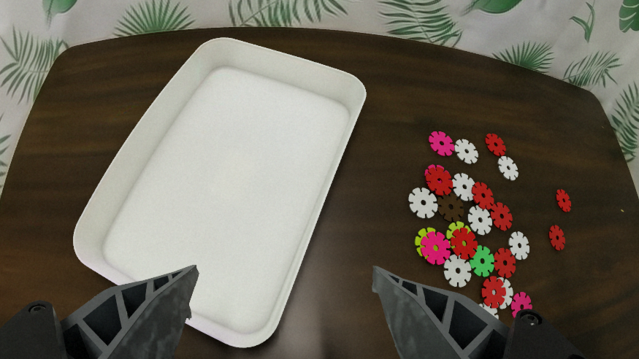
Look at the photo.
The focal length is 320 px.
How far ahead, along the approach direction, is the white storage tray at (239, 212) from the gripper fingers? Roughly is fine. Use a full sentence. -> Projected onto the approach axis, the distance from the fingertips to the white storage tray at (239, 212) comes to 16 centimetres.
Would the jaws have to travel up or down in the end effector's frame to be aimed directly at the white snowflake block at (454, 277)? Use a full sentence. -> To aim directly at the white snowflake block at (454, 277), the end effector must shift, in its own frame, down.
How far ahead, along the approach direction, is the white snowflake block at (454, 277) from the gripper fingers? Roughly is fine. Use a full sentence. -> Projected onto the approach axis, the distance from the fingertips to the white snowflake block at (454, 277) comes to 13 centimetres.
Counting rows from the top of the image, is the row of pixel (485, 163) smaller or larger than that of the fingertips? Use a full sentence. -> The row number is smaller for pixel (485, 163).
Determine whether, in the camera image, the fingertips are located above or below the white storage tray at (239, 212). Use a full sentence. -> The fingertips appear below the white storage tray at (239, 212) in the camera image.
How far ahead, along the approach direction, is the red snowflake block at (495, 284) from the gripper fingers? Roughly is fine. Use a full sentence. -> Projected onto the approach axis, the distance from the fingertips to the red snowflake block at (495, 284) comes to 12 centimetres.
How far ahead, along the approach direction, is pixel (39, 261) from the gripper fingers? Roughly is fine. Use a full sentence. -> Projected onto the approach axis, the distance from the fingertips to pixel (39, 261) comes to 12 centimetres.
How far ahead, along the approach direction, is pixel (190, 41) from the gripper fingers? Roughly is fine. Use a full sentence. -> Projected onto the approach axis, the distance from the fingertips to pixel (190, 41) comes to 29 centimetres.
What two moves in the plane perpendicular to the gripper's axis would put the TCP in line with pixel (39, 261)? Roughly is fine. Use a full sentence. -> The alignment correction needed for pixel (39, 261) in the gripper's frame is 25 centimetres to the left and 5 centimetres down.
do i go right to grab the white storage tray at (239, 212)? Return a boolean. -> false
